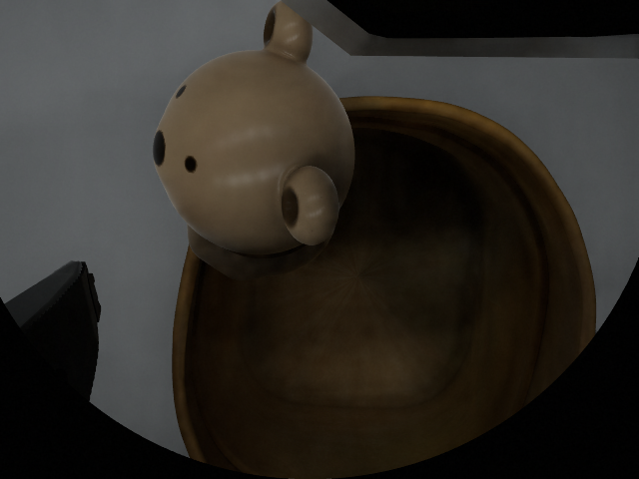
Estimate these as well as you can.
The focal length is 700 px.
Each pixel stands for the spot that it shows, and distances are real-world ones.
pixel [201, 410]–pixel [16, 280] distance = 9.0 cm
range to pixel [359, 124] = 12.6 cm
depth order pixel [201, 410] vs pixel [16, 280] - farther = Pixel [16, 280]
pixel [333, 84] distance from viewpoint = 18.5 cm
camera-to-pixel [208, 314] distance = 14.2 cm
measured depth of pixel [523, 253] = 13.7 cm
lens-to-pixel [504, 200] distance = 13.7 cm
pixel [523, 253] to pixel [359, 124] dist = 4.1 cm
